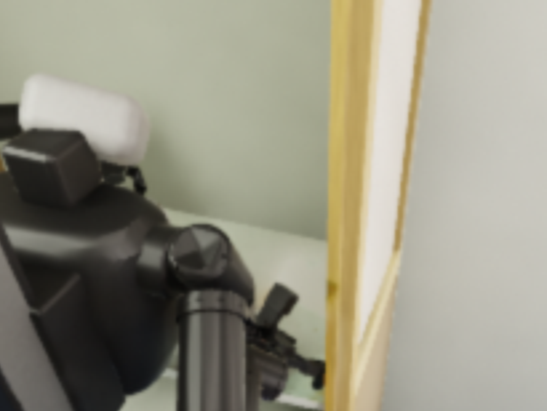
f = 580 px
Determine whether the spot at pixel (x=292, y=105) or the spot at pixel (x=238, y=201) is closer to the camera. The spot at pixel (x=292, y=105)
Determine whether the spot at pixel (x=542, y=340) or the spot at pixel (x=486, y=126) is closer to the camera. The spot at pixel (x=486, y=126)
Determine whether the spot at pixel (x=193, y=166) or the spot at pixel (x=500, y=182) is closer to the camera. The spot at pixel (x=500, y=182)
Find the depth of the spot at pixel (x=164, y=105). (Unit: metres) 1.64 metres
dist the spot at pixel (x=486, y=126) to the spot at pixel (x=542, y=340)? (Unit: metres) 0.72 metres
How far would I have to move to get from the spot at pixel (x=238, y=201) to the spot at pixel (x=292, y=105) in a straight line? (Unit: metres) 0.36 metres
